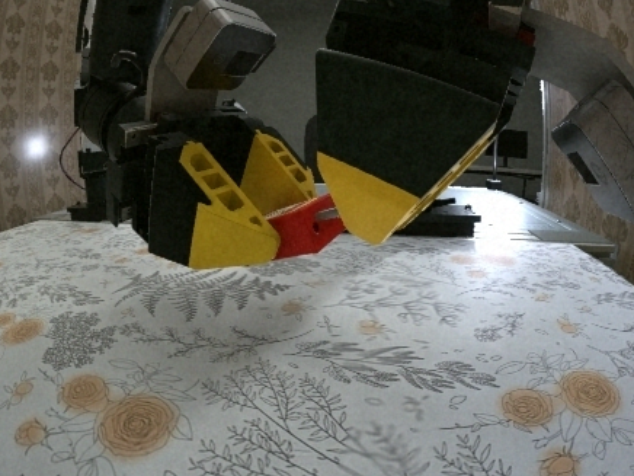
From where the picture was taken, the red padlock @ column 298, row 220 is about 13 cm away.
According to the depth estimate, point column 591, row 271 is 23 cm from the camera.
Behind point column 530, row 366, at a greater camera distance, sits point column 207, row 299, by 9 cm.
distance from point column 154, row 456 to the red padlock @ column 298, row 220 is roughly 12 cm
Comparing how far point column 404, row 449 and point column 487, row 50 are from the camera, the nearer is point column 487, row 50.
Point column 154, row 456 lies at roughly 9 cm from the camera.
